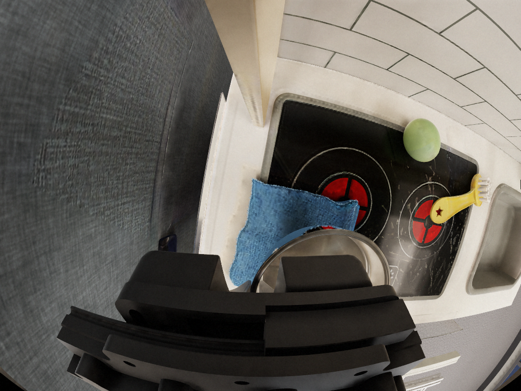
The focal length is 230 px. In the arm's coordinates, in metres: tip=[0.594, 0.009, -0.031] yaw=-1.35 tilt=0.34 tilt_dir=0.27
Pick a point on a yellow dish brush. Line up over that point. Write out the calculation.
Yellow dish brush: at (453, 208)
Where the gripper would land: (257, 255)
Gap right in the image ≈ 0.227 m
Gap up in the image ≈ 0.045 m
Image right, in the arm's axes = (cos(yaw), sin(yaw)) = (cos(-1.35), sin(-1.35)) = (0.219, -0.976)
Image up, in the arm's axes = (-sin(yaw), cos(yaw)) = (0.976, 0.219)
Move = gap right × image right + gap up × image up = 0.227 × (0.219, -0.976) + 0.045 × (0.976, 0.219) = (0.094, -0.212) m
New position = tip + move = (0.594, 0.009) + (0.094, -0.212) = (0.688, -0.203) m
Distance to move = √(0.094² + (-0.212)²) = 0.232 m
Lined up already (within 0.02 m)? 0.232 ≥ 0.02, so no
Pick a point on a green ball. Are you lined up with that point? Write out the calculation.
Green ball: at (415, 134)
Where the gripper would land: (257, 255)
Gap right in the image ≈ 0.140 m
Gap up in the image ≈ 0.118 m
Image right, in the arm's axes = (cos(yaw), sin(yaw)) = (cos(-1.35), sin(-1.35)) = (0.219, -0.976)
Image up, in the arm's axes = (-sin(yaw), cos(yaw)) = (0.976, 0.219)
Move = gap right × image right + gap up × image up = 0.140 × (0.219, -0.976) + 0.118 × (0.976, 0.219) = (0.146, -0.111) m
New position = tip + move = (0.594, 0.009) + (0.146, -0.111) = (0.740, -0.102) m
Distance to move = √(0.146² + (-0.111)²) = 0.183 m
Lined up (within 0.02 m)? 0.183 ≥ 0.02, so no
